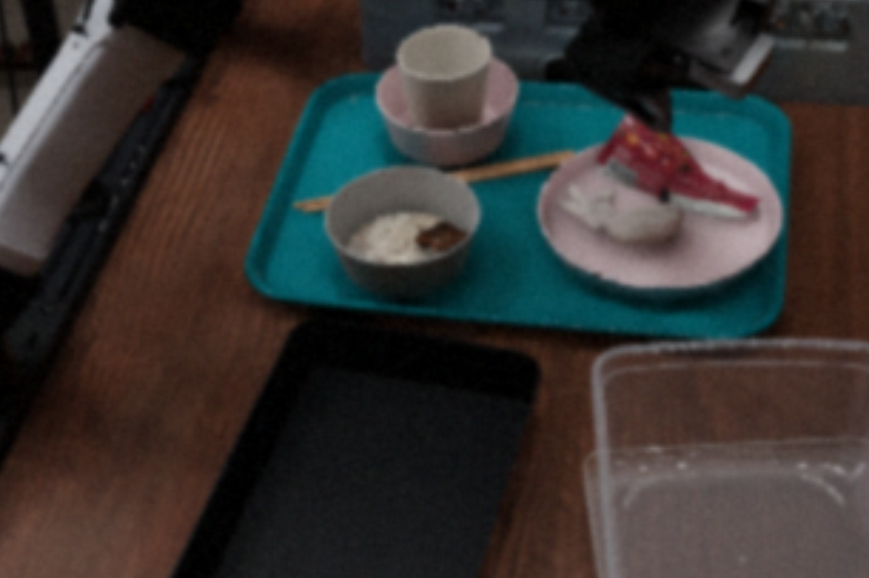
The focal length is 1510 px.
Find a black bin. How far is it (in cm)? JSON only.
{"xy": [303, 505], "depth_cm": 103.6}
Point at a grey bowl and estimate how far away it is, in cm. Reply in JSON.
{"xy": [403, 283], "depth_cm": 114.1}
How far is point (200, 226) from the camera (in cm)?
126.4
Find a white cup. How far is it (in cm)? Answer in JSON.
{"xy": [434, 95], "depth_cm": 123.0}
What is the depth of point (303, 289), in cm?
118.8
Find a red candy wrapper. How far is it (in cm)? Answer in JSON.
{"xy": [679, 177], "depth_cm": 119.2}
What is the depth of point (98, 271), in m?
1.230
